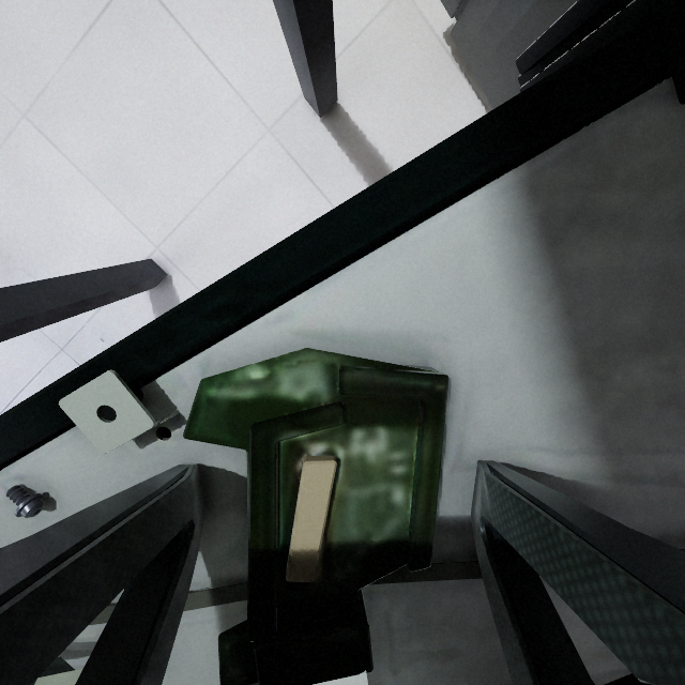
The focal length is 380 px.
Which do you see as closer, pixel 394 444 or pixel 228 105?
pixel 394 444

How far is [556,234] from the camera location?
0.067 m

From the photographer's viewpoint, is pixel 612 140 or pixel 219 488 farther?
pixel 219 488

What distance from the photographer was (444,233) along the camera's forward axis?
2.66 inches

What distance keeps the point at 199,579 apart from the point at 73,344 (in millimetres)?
911

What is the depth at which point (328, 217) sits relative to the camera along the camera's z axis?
0.067 metres

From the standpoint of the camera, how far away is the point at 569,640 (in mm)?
62

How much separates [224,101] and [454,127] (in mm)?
415

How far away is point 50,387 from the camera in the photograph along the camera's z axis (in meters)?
0.077

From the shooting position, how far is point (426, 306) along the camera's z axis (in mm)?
72

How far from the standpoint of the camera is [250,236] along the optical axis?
746 mm

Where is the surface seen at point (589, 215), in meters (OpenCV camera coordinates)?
(0.043, -0.022, 0.066)

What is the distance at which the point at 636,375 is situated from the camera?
7.5 centimetres

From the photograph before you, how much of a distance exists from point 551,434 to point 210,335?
0.239 ft

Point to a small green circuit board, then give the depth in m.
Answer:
(317, 440), 0.068 m

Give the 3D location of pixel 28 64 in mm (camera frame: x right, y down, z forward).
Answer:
(-548, -485, 661)

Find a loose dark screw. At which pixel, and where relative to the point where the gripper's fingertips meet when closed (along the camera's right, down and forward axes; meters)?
(34, 506), offset (-0.065, 0.001, -0.003)

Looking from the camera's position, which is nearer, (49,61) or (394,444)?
(394,444)

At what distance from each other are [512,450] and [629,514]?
33 millimetres
